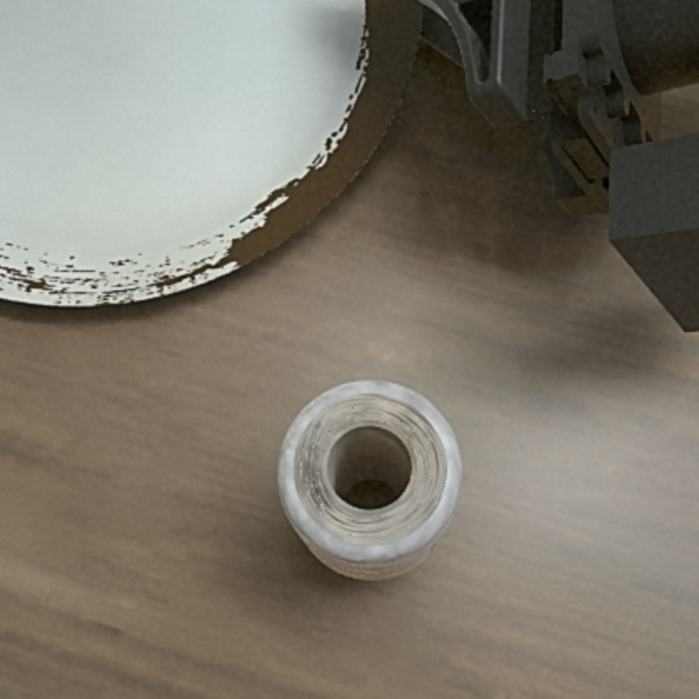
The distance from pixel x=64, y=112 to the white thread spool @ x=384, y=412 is 220 millimeters.
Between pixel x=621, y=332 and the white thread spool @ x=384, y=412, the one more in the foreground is the white thread spool @ x=384, y=412.
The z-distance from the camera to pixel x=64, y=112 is 374 millimeters.
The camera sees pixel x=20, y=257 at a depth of 351 millimeters.
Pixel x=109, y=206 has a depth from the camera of 362 millimeters.
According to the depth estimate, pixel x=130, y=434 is 337 millimeters from the camera.
